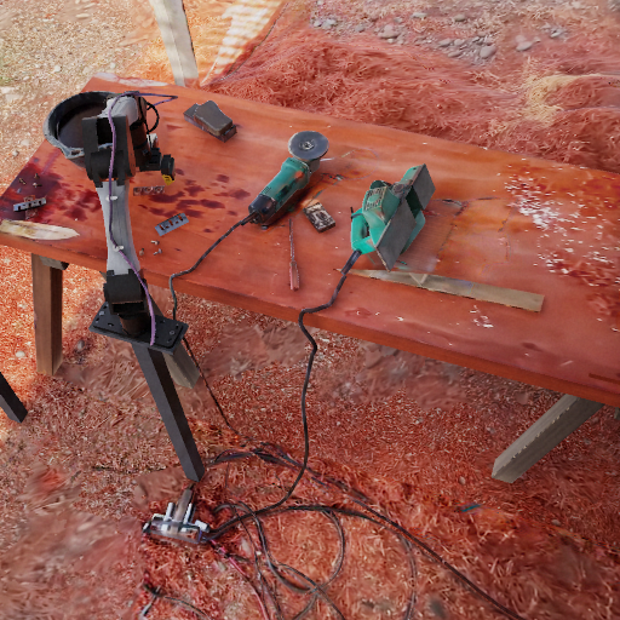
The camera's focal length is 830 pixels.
- Determine whether the green electric planer at (405, 200) is positioned farther from the camera than the sharpening stone at (206, 116).
(A) Yes
(B) No
- B
- Next: the surface at (128, 455) or the green angle grinder at (308, 160), which is closer to the camera?
(A) the surface at (128, 455)
(B) the green angle grinder at (308, 160)
- B
- Which would the camera see as farther away: the small rectangular block at (322, 217) or the surface at (572, 442)?
(A) the small rectangular block at (322, 217)
(B) the surface at (572, 442)
- B
- Can you tell how far the flat narrow strip at (409, 280) is from the camera?
(A) 17.08 metres
(B) 8.23 metres
(C) 3.96 metres
(D) 1.91 metres
- D
- How far away from the viewer does the surface at (392, 355) sit?
(A) 2.70 metres
(B) 1.24 metres
(C) 5.85 metres
(D) 12.68 metres
- A
- So how far is the sharpening stone at (206, 116) from the flat narrow strip at (409, 280)?
(A) 0.74 metres
(B) 1.11 metres
- A
- The surface at (27, 290) — depth?
(A) 2.95 metres
(B) 4.80 metres
- A
- Measure the straight-line distance from the surface at (572, 442) to the green electric planer at (405, 200).
(A) 3.65 metres
(B) 1.96 metres
(C) 1.05 metres
(D) 0.57 metres
- C
